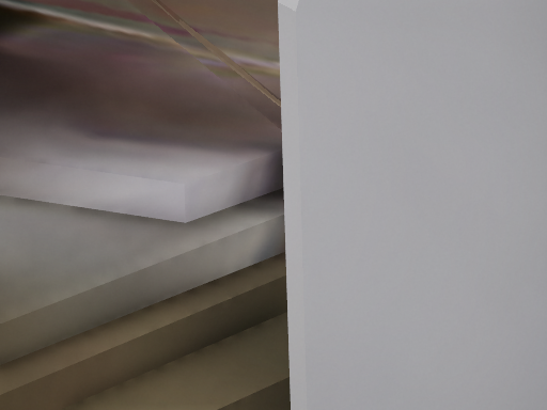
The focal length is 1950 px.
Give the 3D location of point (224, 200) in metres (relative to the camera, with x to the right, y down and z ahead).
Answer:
(-0.013, -0.001, 0.515)

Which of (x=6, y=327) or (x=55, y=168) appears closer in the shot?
(x=6, y=327)

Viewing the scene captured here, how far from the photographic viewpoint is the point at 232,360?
19.73 inches

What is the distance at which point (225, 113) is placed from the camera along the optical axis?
0.54 metres

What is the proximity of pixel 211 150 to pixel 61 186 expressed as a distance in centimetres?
4.1

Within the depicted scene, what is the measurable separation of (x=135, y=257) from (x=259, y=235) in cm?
3.6

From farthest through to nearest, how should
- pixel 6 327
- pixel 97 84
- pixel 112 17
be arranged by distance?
pixel 112 17
pixel 97 84
pixel 6 327

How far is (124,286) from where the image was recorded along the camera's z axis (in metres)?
0.49

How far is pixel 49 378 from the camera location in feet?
1.56

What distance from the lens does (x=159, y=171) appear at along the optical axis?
510 millimetres

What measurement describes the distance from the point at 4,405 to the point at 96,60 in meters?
0.13

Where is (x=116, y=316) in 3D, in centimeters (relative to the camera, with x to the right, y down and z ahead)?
(-4.0, 2.8, 49.5)

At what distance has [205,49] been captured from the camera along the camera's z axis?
57.4cm

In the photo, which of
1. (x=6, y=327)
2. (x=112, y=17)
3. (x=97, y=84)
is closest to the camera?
(x=6, y=327)

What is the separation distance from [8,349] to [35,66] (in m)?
0.11

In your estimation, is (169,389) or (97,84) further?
(97,84)

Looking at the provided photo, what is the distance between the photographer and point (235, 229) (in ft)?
1.67

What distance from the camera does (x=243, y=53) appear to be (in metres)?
0.57

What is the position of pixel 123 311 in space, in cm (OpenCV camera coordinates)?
(-3.8, 2.7, 49.6)

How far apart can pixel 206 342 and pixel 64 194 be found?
0.182 ft

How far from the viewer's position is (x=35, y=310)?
1.568ft

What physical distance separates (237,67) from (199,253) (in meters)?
0.08

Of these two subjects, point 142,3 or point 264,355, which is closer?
point 264,355
